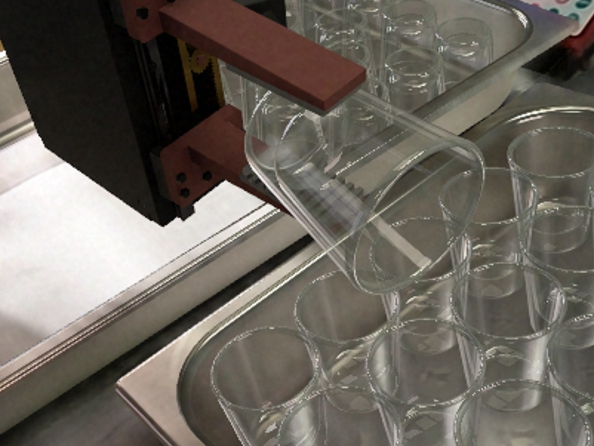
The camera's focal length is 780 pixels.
please estimate depth for the clear cup at column 365, row 156
Reply in plain English.
Answer: Estimated at 209 millimetres.
Please tell me whether point column 76, row 203 or point column 49, row 88 is farther from the camera. Reply in plain English.
Answer: That's point column 76, row 203.
Determine whether point column 85, row 134 is positioned at a distance of less than 700 millimetres from the camera. (Y/N)
Answer: Y
Find the depth of point column 89, row 104. Reply in plain English.
Answer: Around 300 millimetres.
Depth order question: does point column 80, row 150 come after point column 262, row 18 going away from the camera? (Y/N)
Answer: Y
Where along the depth axis is point column 68, row 334, counting from the camera? Reply in plain English.
Answer: I'd say 397 millimetres.
Checking: how far is point column 68, row 334 from the clear cup at column 365, row 156? Reply in plain English.
Answer: Around 244 millimetres, point to point.
